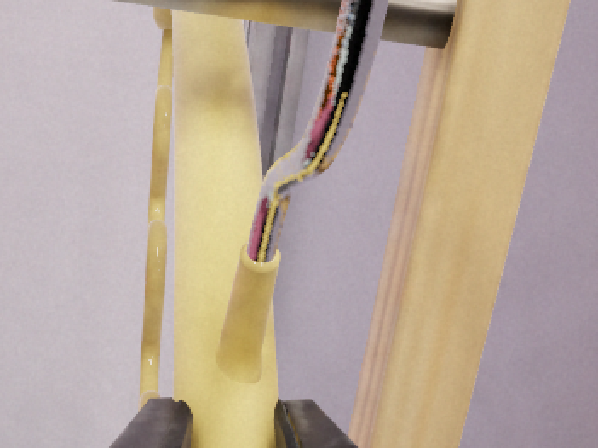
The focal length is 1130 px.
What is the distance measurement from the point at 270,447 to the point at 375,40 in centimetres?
6.0

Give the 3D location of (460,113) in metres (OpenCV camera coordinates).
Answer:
(0.020, -0.013, 0.138)

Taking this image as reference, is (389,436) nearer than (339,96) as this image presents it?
No

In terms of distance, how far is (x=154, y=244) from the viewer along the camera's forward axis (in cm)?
25.3

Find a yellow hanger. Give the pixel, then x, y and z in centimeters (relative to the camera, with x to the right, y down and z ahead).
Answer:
(225,275), at (-0.9, 0.6, 13.4)

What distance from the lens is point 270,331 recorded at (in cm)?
13.2

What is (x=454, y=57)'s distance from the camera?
13.6 centimetres

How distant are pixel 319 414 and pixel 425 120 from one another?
0.048 metres

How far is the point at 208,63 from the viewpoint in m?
0.166

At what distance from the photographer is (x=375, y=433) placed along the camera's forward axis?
158 millimetres

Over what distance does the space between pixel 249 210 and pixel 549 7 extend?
0.044m

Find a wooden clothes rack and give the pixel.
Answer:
(431, 309)

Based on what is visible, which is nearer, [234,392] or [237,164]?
[234,392]

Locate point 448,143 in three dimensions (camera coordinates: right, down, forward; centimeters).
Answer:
(1.8, -1.0, 14.0)

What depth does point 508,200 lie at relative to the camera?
0.469ft

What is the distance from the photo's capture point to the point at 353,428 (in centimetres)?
17.9

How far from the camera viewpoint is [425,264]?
14.7 centimetres
